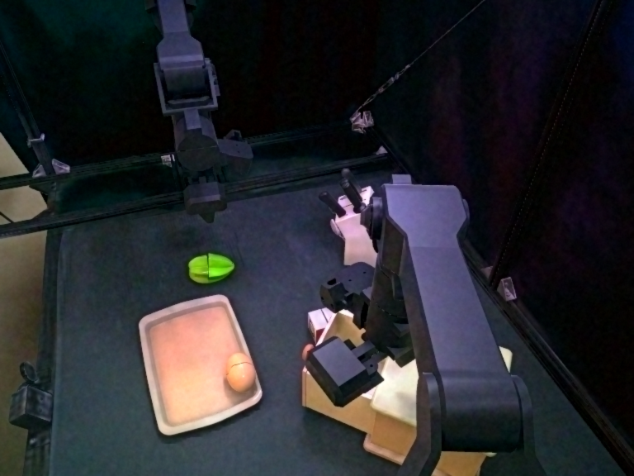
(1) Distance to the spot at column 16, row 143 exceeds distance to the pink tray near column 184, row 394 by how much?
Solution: 334 mm
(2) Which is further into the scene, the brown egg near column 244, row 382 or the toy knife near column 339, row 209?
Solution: the toy knife
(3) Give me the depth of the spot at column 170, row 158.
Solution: 1133 mm
